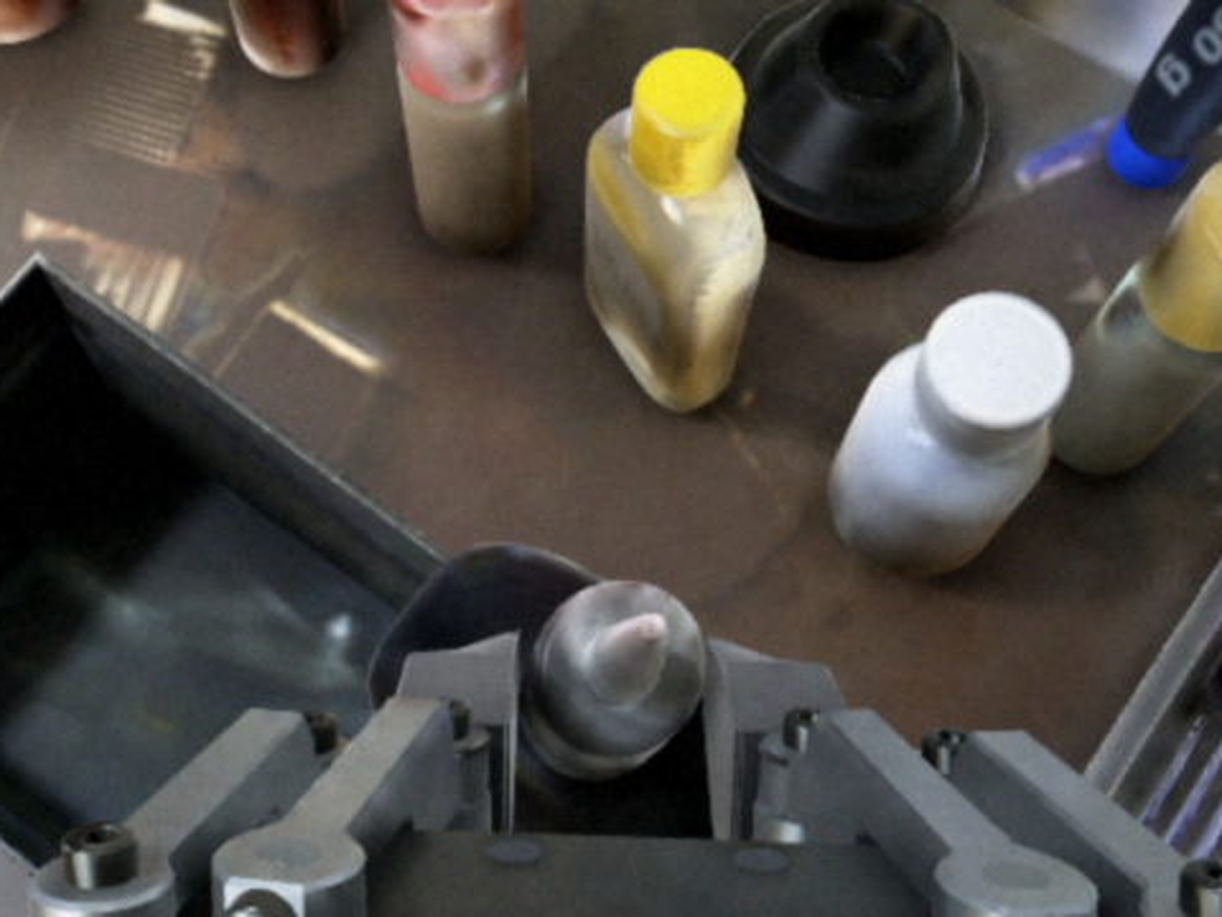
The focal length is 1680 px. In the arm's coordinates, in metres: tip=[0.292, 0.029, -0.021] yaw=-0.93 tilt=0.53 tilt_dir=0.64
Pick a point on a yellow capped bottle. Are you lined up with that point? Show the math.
Yellow capped bottle: at (653, 248)
Where the gripper would land: (605, 655)
Error right in the image ~ 0.012 m
Error up in the image ~ 0.120 m
Image right, in the arm's axes = (cos(yaw), sin(yaw)) = (cos(-0.93), sin(-0.93)) = (0.598, -0.802)
Image up, in the arm's axes = (-sin(yaw), cos(yaw)) = (0.802, 0.598)
Move = error right * image right + error up * image up = 0.012 * (0.598, -0.802) + 0.120 * (0.802, 0.598) = (0.103, 0.062) m
New position = tip + move = (0.292, 0.029) + (0.103, 0.062) = (0.395, 0.091) m
Length of the move = sqrt(0.103**2 + 0.062**2) = 0.120 m
Lined up (within 0.02 m)? 0.120 >= 0.02, so no
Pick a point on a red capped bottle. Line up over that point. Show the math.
Red capped bottle: at (479, 154)
Where the gripper would land: (605, 655)
Error right in the image ~ -0.030 m
Error up in the image ~ 0.159 m
Image right, in the arm's axes = (cos(yaw), sin(yaw)) = (cos(-0.93), sin(-0.93)) = (0.598, -0.802)
Image up, in the arm's axes = (-sin(yaw), cos(yaw)) = (0.802, 0.598)
Move = error right * image right + error up * image up = -0.030 * (0.598, -0.802) + 0.159 * (0.802, 0.598) = (0.110, 0.119) m
New position = tip + move = (0.292, 0.029) + (0.110, 0.119) = (0.402, 0.148) m
Length of the move = sqrt(0.110**2 + 0.119**2) = 0.162 m
Lined up before moving (within 0.02 m)? 0.162 >= 0.02, so no
